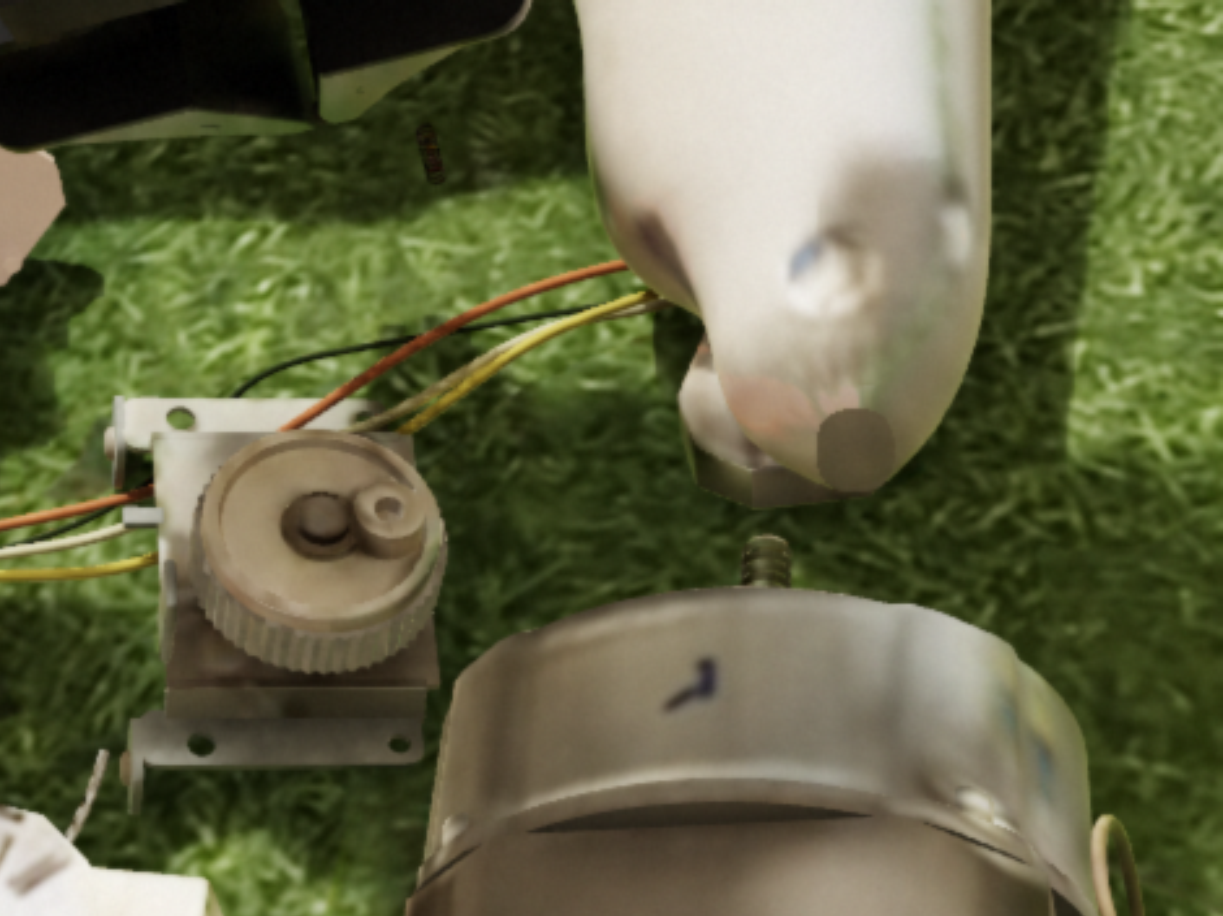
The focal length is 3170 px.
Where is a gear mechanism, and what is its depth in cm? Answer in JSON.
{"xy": [300, 615], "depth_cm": 43.8}
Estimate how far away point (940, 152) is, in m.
0.450
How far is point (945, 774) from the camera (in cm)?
35.7
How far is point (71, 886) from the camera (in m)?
0.441
